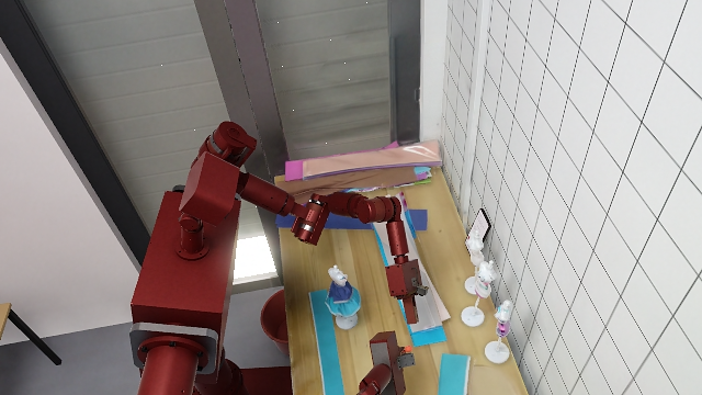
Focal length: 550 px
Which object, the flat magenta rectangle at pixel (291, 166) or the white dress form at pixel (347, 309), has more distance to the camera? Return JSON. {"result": "flat magenta rectangle"}
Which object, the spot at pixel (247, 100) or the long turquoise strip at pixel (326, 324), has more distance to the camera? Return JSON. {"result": "spot at pixel (247, 100)"}
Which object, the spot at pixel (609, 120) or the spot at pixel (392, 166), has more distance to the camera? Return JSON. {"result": "spot at pixel (392, 166)"}
